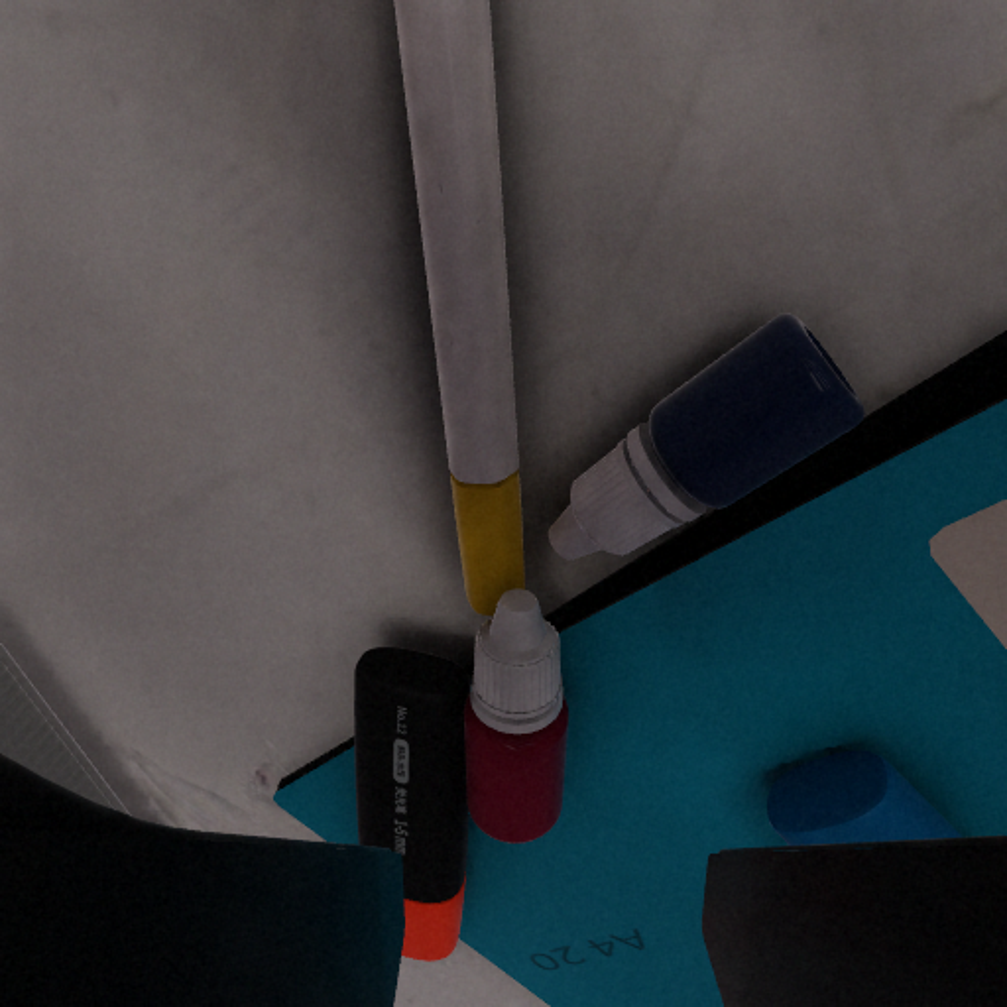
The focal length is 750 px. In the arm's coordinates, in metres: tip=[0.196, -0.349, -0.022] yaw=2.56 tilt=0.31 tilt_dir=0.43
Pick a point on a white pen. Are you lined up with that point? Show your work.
White pen: at (453, 113)
Where the gripper would land: (594, 547)
Gap right in the image: about -0.024 m
Gap up in the image: about 0.078 m
Image right, in the arm's axes = (cos(yaw), sin(yaw)) = (cos(2.56), sin(2.56)) = (-0.836, 0.549)
Image up, in the arm's axes = (-sin(yaw), cos(yaw)) = (-0.549, -0.836)
Move = gap right * image right + gap up * image up = -0.024 * (-0.836, 0.549) + 0.078 * (-0.549, -0.836) = (-0.023, -0.078) m
New position = tip + move = (0.196, -0.349) + (-0.023, -0.078) = (0.173, -0.427) m
Length of the move = sqrt((-0.023)^2 + (-0.078)^2) = 0.081 m
Lined up (within 0.02 m)? 0.081 >= 0.02, so no
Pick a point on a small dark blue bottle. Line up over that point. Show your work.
Small dark blue bottle: at (764, 427)
Where the gripper would land: (594, 547)
Gap right in the image: about 0.024 m
Gap up in the image: about 0.038 m
Image right, in the arm's axes = (cos(yaw), sin(yaw)) = (cos(2.56), sin(2.56)) = (-0.836, 0.549)
Image up, in the arm's axes = (-sin(yaw), cos(yaw)) = (-0.549, -0.836)
Move = gap right * image right + gap up * image up = 0.024 * (-0.836, 0.549) + 0.038 * (-0.549, -0.836) = (-0.041, -0.019) m
New position = tip + move = (0.196, -0.349) + (-0.041, -0.019) = (0.155, -0.368) m
Length of the move = sqrt((-0.041)^2 + (-0.019)^2) = 0.045 m
Lined up to begin with (within 0.02 m)? 0.045 >= 0.02, so no
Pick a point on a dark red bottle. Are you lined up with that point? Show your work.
Dark red bottle: at (500, 768)
Where the gripper would land: (594, 547)
Gap right in the image: about -0.015 m
Gap up in the image: about -0.034 m
Image right, in the arm's axes = (cos(yaw), sin(yaw)) = (cos(2.56), sin(2.56)) = (-0.836, 0.549)
Image up, in the arm's axes = (-sin(yaw), cos(yaw)) = (-0.549, -0.836)
Move = gap right * image right + gap up * image up = -0.015 * (-0.836, 0.549) + (-0.034) * (-0.549, -0.836) = (0.031, 0.020) m
New position = tip + move = (0.196, -0.349) + (0.031, 0.020) = (0.227, -0.329) m
Length of the move = sqrt(0.031^2 + 0.020^2) = 0.037 m
Lined up (within 0.02 m)? 0.037 >= 0.02, so no
